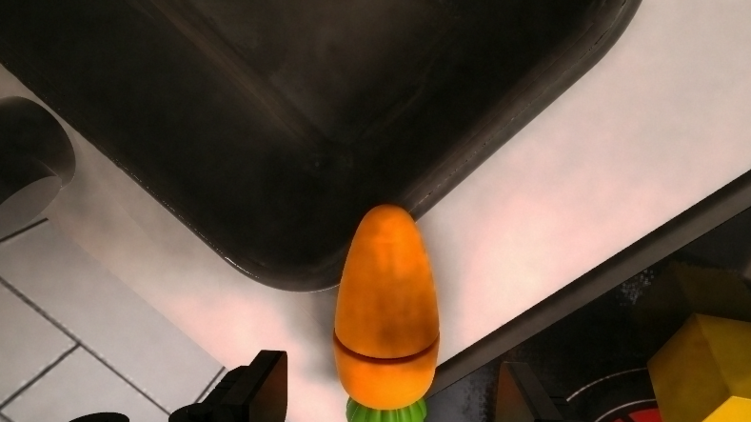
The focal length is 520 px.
[request] How far away is the orange carrot at pixel (372, 276) from the hand's fingertips? In centimetres, please. Leave out the unit.
[reply] 3
[request] By how much should the gripper move forward to bring its tips level with the faucet? In centimetres, please. Leave out the unit.
[reply] 4
[request] how far away is point (429, 311) from the camera in this shot
In centimetres, please. Leave out the unit.
[reply] 17
[request] quick check: the faucet left or right of the tool tip
[reply] left
[request] Estimate the sideways and vertical offset of point (566, 190) from the gripper's line of sight. In centimetres, please. Leave out the unit. Positive means right and down.
[reply] [5, -6]
